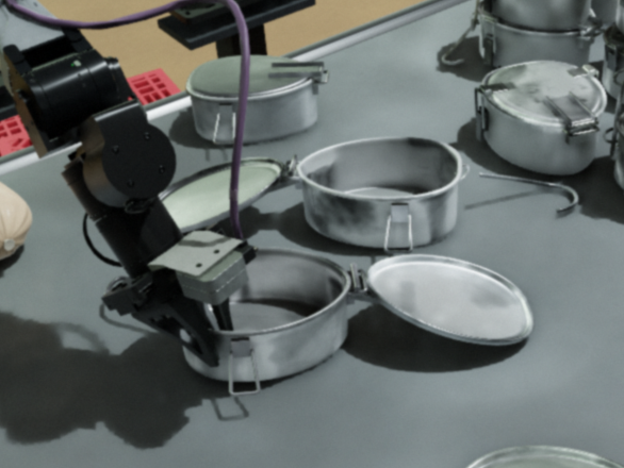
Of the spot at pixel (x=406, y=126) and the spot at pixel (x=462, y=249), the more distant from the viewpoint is the spot at pixel (x=406, y=126).
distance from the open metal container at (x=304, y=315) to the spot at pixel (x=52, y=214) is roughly 0.357 m
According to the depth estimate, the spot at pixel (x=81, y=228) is 1.085 m from the camera.
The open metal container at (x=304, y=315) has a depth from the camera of 0.925 m.
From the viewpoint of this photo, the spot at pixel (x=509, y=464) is 0.751 m away.
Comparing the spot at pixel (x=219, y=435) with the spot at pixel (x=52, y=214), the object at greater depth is the spot at pixel (x=52, y=214).
